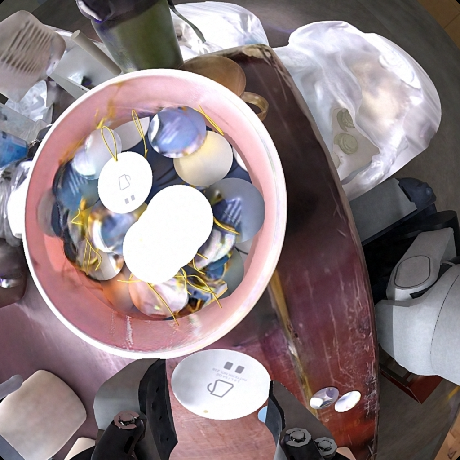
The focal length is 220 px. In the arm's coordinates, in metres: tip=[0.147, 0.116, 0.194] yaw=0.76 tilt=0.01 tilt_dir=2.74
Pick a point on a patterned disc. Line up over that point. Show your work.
Patterned disc: pixel (326, 397)
Where the gripper would land: (226, 294)
Error right in the picture ≈ 0.164 m
Error up in the picture ≈ -0.195 m
Picture right, in the arm's axes = (cos(yaw), sin(yaw)) = (cos(0.76), sin(0.76)) = (0.725, 0.689)
Picture up, in the arm's axes = (-sin(yaw), cos(yaw)) = (-0.689, 0.725)
Move = error right · picture right + error up · picture up = 0.164 · (0.725, 0.689) + (-0.195) · (-0.689, 0.725) = (0.253, -0.028) m
New position = tip + move = (0.147, 0.116) + (0.253, -0.028) = (0.400, 0.088) m
Length of the move = √(0.253² + (-0.028)²) = 0.255 m
Lined up before the move (within 0.02 m)? 0.255 ≥ 0.02, so no
